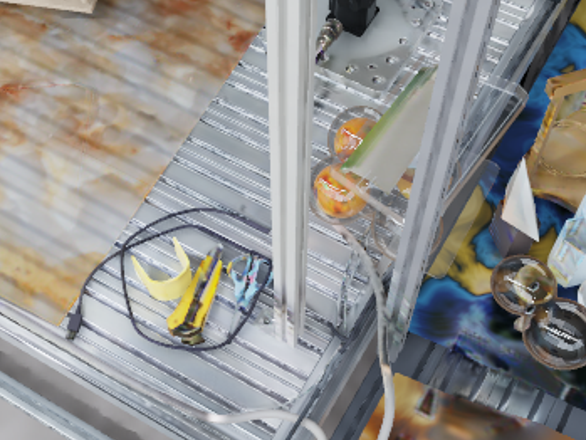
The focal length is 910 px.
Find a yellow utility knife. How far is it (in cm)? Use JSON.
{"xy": [193, 321], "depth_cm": 118.1}
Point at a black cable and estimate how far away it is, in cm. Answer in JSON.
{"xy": [73, 323], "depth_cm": 119.7}
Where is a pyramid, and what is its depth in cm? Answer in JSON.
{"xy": [519, 205], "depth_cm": 126.7}
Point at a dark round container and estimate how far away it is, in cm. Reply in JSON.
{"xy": [570, 341], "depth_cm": 118.7}
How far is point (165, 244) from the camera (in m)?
1.263
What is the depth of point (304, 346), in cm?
119.4
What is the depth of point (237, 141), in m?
1.346
